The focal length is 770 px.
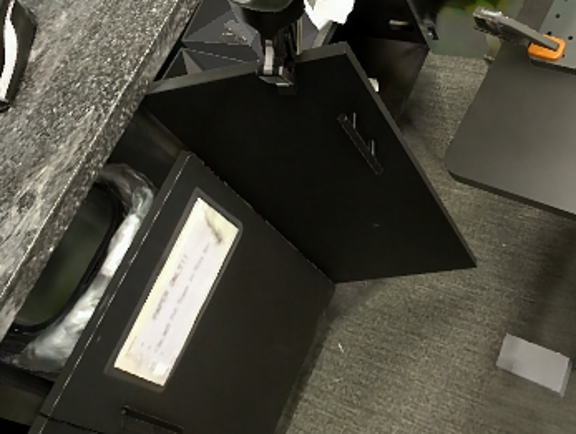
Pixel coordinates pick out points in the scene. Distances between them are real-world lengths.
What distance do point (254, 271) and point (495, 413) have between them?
1.800ft

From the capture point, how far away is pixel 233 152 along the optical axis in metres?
1.167

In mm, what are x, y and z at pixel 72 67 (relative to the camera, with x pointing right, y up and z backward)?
(-292, 204, -1072)

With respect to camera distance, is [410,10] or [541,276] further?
[410,10]

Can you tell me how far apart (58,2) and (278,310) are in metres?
0.658

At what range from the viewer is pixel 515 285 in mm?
1569

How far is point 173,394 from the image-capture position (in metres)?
1.267

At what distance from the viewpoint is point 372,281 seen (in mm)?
1715

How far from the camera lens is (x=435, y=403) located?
5.062ft

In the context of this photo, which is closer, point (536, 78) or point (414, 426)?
point (536, 78)

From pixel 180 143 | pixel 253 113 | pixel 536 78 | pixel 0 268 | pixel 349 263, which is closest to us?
pixel 536 78

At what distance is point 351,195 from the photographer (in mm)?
1266

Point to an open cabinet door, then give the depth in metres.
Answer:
(351, 187), 1.240 metres

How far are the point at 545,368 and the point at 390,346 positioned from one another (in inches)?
13.14

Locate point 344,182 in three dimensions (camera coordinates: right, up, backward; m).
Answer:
(0.090, 0.056, -1.226)

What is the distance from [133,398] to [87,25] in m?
0.544

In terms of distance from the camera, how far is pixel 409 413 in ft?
5.113

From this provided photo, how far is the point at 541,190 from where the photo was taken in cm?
77.2
